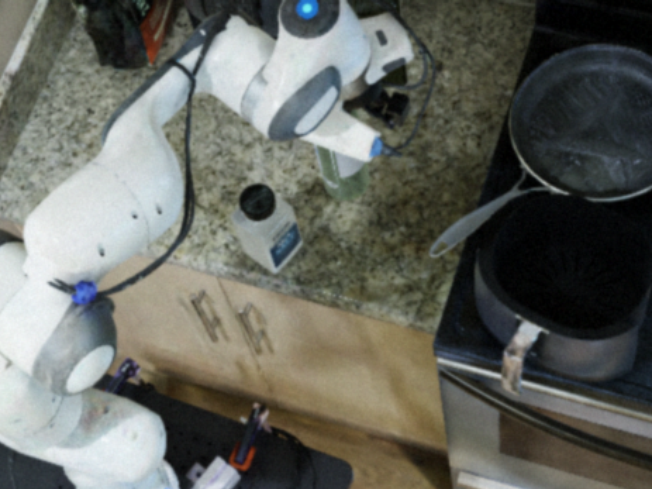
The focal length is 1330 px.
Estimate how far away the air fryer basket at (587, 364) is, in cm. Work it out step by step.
Real size ≈ 26.7 cm
Edges: (550, 194), (582, 380)
Size in pixels = sqrt((582 - 550)^2 + (380 - 194)^2) = 189 px
Distance from the camera = focal length * real size / size in pixels = 1330 * 26.7 / 189 = 187.9 cm
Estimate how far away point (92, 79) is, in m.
2.331
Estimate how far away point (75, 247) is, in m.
1.392
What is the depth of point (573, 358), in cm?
184.3
